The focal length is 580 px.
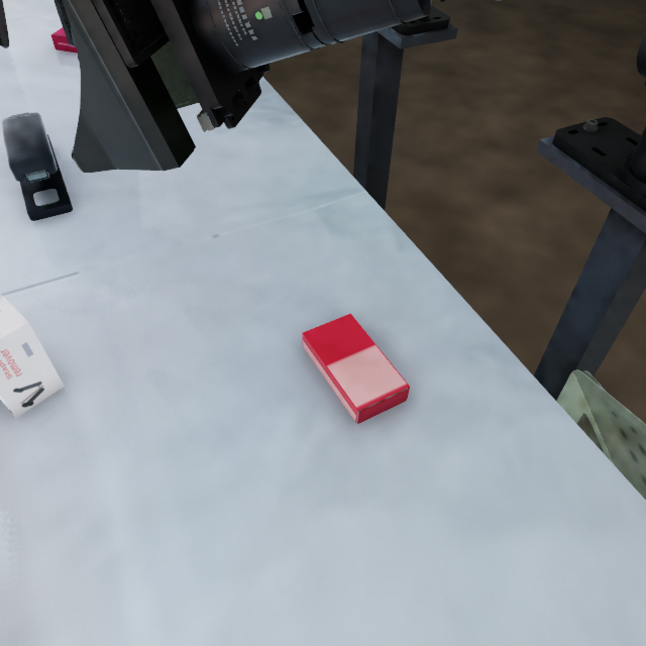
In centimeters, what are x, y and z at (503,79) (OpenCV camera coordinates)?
(61.2, -82.8, 198.7)

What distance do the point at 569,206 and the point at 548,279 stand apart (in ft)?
0.992

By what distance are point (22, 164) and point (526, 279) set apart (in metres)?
1.110

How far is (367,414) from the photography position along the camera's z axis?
1.102 feet

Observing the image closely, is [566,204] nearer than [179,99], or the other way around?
[179,99]

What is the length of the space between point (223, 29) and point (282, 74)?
185.4 cm

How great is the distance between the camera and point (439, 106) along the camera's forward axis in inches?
72.80

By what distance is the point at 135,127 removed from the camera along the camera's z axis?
28.8cm

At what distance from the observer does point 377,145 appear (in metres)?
0.892

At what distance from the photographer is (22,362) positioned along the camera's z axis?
32.1 centimetres

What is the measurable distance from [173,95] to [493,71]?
6.331 ft

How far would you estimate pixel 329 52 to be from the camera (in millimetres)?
2109

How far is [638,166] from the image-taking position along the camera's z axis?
46.4 cm

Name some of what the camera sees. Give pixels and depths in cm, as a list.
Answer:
- black stapler (33, 153): 43.8 cm
- staple box (359, 382): 34.2 cm

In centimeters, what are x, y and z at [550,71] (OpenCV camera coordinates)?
(79.2, -87.7, 203.5)

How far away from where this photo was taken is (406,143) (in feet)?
5.556

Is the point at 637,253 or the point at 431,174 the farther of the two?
the point at 431,174

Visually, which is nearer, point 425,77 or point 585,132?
point 585,132
